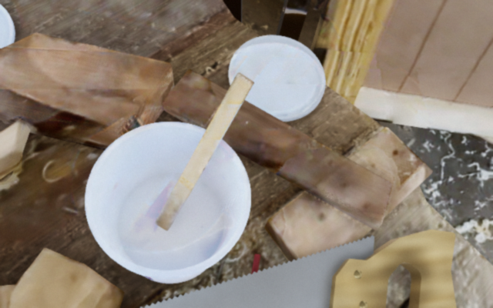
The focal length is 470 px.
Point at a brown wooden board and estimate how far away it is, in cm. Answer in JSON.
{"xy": [266, 136], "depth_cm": 45.8}
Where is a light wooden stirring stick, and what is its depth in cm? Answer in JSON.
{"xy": [186, 186], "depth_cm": 39.1}
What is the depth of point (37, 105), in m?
0.43
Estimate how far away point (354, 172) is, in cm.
44.4
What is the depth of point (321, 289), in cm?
41.8
